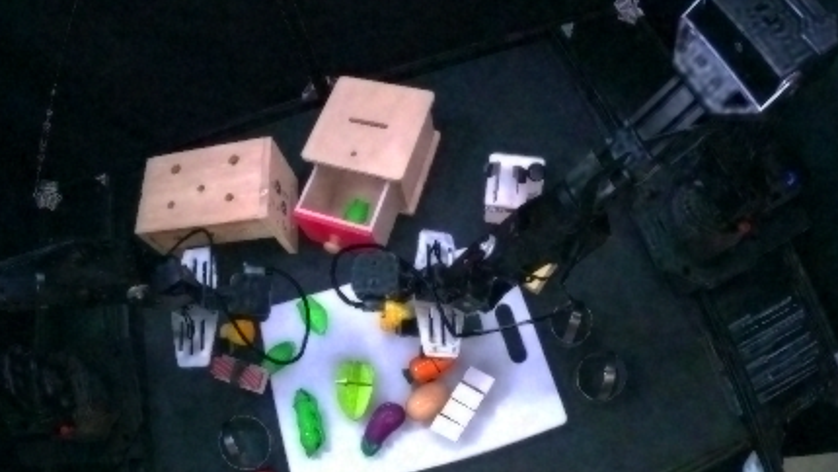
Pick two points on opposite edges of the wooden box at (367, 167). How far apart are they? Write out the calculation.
Physical size: about 18.8 cm
Endpoints: (304, 146), (422, 186)
Apparent size = sqrt((422 - 304)^2 + (186 - 146)^2) = 125 px
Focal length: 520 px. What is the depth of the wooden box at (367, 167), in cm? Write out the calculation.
Distance from the camera = focal length * physical size / apparent size = 520 * 18.8 / 125 = 78.2 cm
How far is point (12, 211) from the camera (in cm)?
77.6
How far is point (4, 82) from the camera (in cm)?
66.7
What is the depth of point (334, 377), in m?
0.65
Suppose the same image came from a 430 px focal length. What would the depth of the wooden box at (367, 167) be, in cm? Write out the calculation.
Distance from the camera = focal length * physical size / apparent size = 430 * 18.8 / 125 = 64.7 cm
